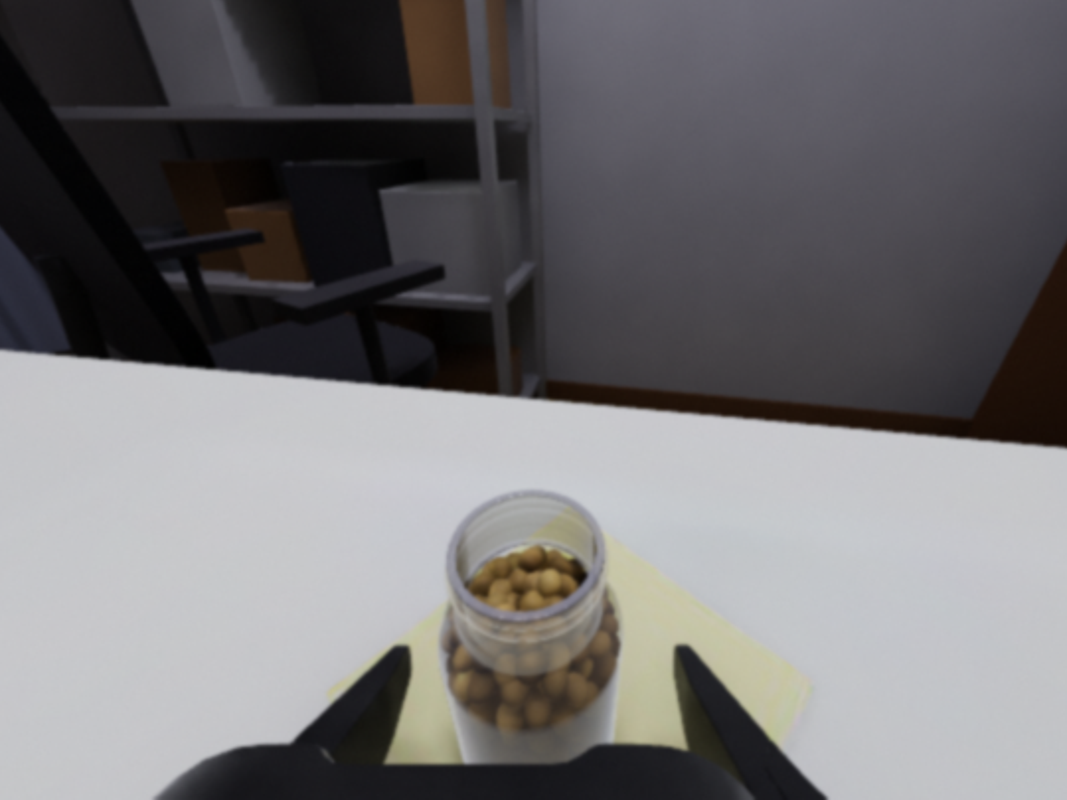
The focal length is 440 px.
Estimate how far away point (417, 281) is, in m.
0.738
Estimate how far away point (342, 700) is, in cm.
10.6
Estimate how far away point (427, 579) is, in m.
0.190
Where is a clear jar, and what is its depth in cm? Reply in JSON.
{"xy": [530, 702], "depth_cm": 9.2}
